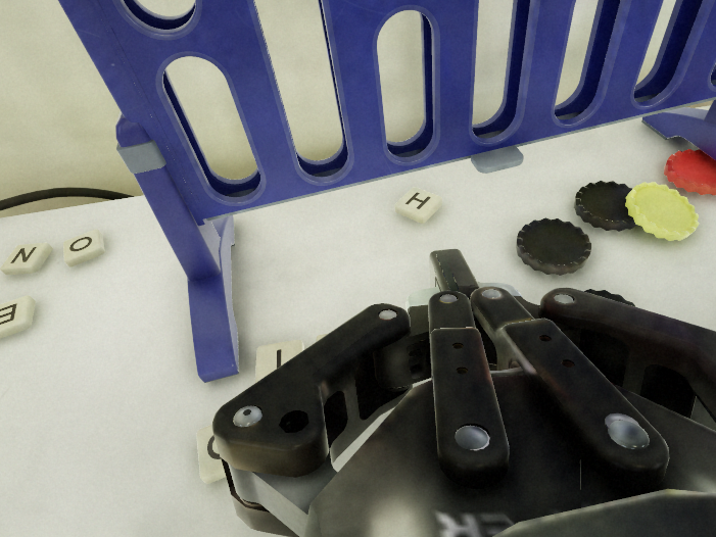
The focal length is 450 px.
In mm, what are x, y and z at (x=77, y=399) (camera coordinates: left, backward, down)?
(116, -191, 54)

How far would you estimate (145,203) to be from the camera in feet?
0.91

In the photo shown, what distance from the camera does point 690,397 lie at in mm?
110

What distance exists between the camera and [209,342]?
0.608 feet

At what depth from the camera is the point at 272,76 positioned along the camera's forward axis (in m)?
0.14

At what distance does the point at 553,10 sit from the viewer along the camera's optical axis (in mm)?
148

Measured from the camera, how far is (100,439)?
17.7cm

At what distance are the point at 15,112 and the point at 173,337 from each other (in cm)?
23.1

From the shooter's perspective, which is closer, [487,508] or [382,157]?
[487,508]

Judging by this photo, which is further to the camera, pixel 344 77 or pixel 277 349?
pixel 277 349

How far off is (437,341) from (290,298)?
0.393 ft

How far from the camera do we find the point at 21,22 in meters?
0.27

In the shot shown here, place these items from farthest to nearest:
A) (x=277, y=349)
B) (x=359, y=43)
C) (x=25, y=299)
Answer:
(x=25, y=299) → (x=277, y=349) → (x=359, y=43)

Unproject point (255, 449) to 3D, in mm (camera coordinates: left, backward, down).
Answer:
(19, -87, 34)

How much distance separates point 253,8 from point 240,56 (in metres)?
0.01

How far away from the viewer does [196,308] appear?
0.19 meters

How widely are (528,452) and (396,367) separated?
49mm
